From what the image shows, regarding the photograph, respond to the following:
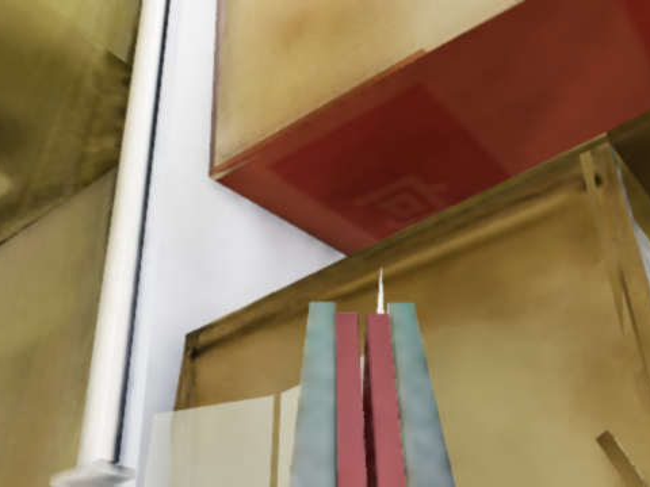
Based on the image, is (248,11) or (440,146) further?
(248,11)

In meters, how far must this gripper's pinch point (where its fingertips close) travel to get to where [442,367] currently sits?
0.054

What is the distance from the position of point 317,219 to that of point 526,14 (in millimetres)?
122

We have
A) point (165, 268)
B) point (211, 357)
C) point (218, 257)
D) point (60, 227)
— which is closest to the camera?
point (211, 357)

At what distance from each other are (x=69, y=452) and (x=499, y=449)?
328mm

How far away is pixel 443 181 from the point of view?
274 millimetres

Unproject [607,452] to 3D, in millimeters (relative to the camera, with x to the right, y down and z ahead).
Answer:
(48, 36, 121)

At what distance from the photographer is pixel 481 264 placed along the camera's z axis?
0.518 feet

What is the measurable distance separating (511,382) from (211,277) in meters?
0.133

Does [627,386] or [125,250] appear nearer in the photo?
[627,386]

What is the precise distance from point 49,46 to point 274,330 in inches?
13.07

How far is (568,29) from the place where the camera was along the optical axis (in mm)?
212

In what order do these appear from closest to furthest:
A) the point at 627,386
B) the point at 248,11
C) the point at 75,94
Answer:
the point at 627,386
the point at 248,11
the point at 75,94

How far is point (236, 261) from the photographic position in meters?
0.262

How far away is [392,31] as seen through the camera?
9.17 inches

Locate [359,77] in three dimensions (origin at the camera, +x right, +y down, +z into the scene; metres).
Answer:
(0.011, -0.055, 0.234)

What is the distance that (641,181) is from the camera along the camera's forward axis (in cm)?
16.1

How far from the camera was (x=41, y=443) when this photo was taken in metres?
0.424

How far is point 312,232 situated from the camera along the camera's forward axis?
0.304 m

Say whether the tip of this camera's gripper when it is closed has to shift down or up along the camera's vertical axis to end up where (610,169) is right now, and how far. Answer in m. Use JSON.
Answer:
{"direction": "up", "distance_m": 0.034}

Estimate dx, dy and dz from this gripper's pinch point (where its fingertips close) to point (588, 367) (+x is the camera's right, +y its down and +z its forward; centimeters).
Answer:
(4.4, 0.5, 2.8)

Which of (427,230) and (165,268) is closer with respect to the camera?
(427,230)

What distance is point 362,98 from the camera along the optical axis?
233 mm

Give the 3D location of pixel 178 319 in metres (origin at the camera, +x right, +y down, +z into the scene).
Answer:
(-0.047, 0.025, 0.228)

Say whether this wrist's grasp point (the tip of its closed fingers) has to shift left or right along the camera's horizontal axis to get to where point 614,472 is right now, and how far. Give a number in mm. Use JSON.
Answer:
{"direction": "right", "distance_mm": 44}

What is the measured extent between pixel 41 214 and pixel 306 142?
401 mm

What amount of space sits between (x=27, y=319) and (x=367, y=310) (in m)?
0.401
